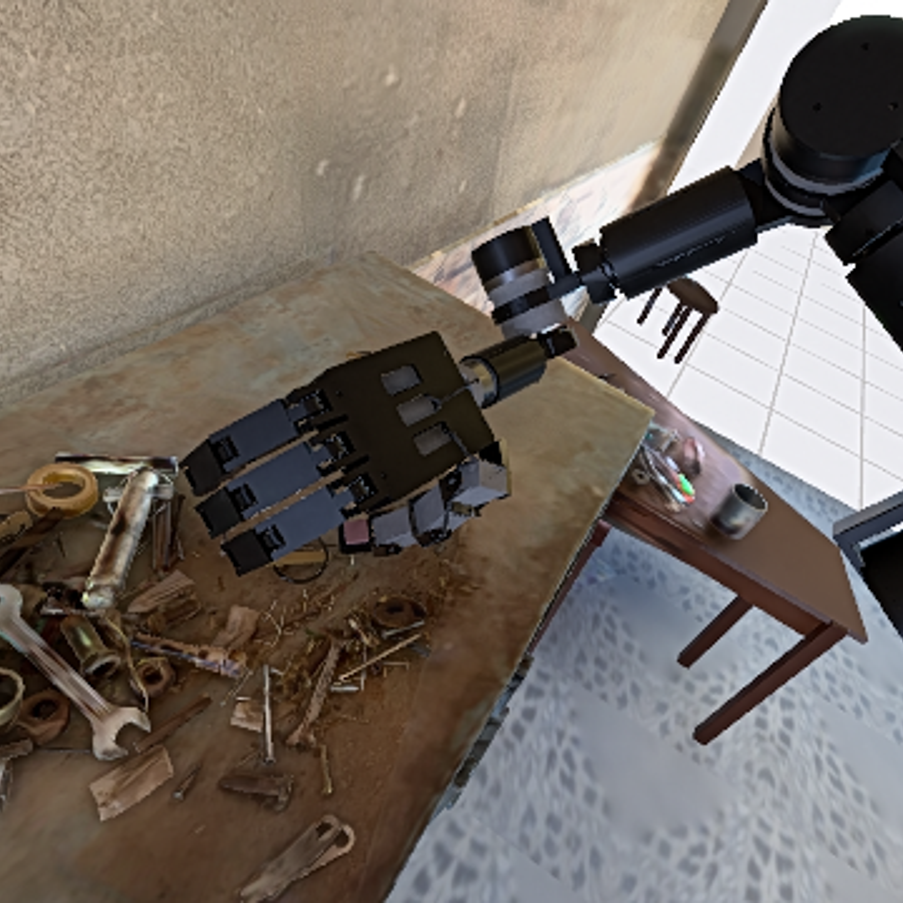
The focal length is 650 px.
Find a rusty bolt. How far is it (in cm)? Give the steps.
Position in the image: (221, 658)
Edge pixels: (136, 634), (245, 667)
Apparent size = √((245 - 136)² + (667 - 634)²) = 114 px
Real size ≈ 8.2 cm
Distance = focal length × real size / apparent size = 650 × 8.2 / 114 = 46.8 cm
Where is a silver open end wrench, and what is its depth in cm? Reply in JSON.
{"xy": [106, 733], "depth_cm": 42.0}
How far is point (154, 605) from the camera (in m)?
0.497
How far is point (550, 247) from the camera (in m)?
0.646
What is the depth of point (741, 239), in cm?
58.2
